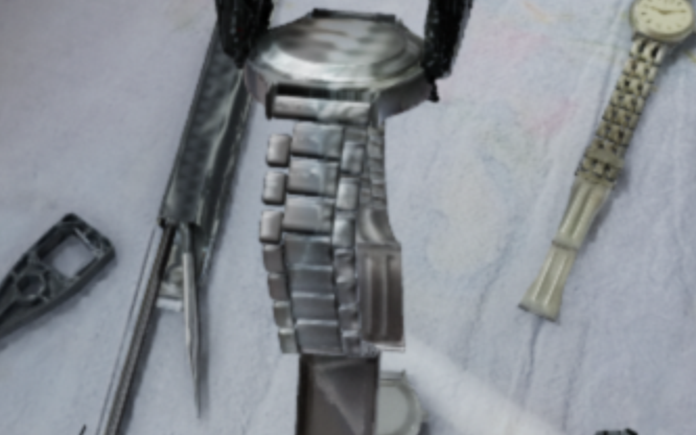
Input: how far apart the spot at [287, 57] and the small silver wristwatch at [396, 394]
A: 25 centimeters B: 12 centimeters C: 17 centimeters D: 37 centimeters
Output: C
Input: From this vantage point, how far off is the spot at [655, 13]?
A: 119 centimeters B: 71 centimeters C: 43 centimeters
Output: C
Input: How far would I have to move to get from the spot at [180, 249] to the small gold tone wristwatch at [667, 15] in a straight line?
A: 12 centimeters B: 22 centimeters
Output: B
Input: Distance from camera to the small gold tone wristwatch at [667, 15] minus distance to the spot at [337, 272]: what is it?
A: 40 centimeters B: 67 centimeters C: 24 centimeters
Output: C
Input: Which sits in front relative to the camera, the small silver wristwatch at [396, 394] or the spot at [272, 193]?
A: the spot at [272, 193] B: the small silver wristwatch at [396, 394]
Output: A
Input: Estimate how far from the lens the spot at [180, 249] is.
A: 23 centimeters B: 37 centimeters
Output: B
Input: Depth estimate for the spot at [256, 3], please.
A: 20 centimeters B: 11 centimeters
Output: A
Input: depth from camera for the spot at [314, 262]
A: 18 centimeters B: 82 centimeters C: 39 centimeters
Output: A
